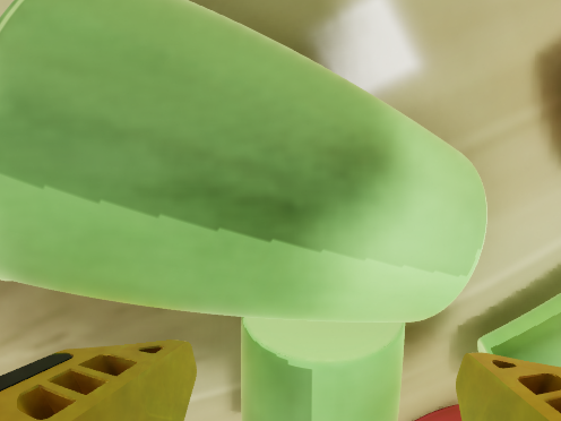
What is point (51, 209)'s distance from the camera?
3.5cm

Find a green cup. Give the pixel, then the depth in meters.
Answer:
(129, 191), 0.037 meters

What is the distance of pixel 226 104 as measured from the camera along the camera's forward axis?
40 millimetres

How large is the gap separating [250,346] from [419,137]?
58mm

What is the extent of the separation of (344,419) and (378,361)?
0.68 inches

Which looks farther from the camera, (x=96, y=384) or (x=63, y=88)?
(x=96, y=384)

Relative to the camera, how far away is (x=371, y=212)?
0.05 metres

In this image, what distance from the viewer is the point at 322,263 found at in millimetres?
47

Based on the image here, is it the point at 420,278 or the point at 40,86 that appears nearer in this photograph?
the point at 40,86

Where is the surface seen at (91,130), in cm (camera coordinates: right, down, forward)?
(-2.1, -0.9, 3.4)

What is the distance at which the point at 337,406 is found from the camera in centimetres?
7.0

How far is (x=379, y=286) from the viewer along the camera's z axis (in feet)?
0.17

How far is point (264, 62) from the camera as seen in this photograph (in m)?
0.04

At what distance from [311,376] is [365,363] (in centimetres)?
1.2

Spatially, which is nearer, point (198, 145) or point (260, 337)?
point (198, 145)

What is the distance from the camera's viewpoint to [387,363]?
72 millimetres

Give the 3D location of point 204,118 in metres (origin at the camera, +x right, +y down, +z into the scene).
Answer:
(-0.009, -0.010, 0.039)
